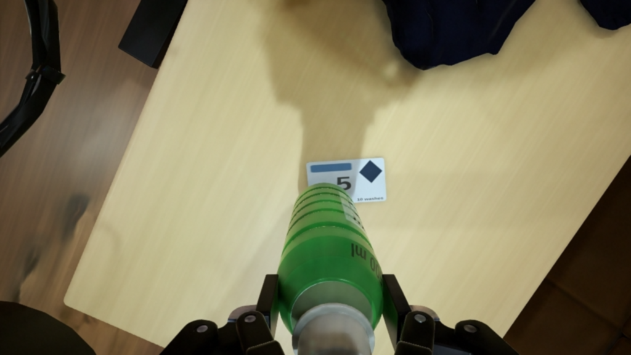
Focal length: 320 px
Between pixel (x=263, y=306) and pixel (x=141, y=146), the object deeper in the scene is pixel (x=141, y=146).
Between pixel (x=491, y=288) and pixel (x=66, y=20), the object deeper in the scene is pixel (x=66, y=20).
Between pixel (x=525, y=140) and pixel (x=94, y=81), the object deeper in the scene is pixel (x=94, y=81).
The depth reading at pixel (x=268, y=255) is 36.7 cm.
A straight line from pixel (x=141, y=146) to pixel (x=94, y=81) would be 56.8 cm long.
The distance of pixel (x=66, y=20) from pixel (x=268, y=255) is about 77.9 cm.
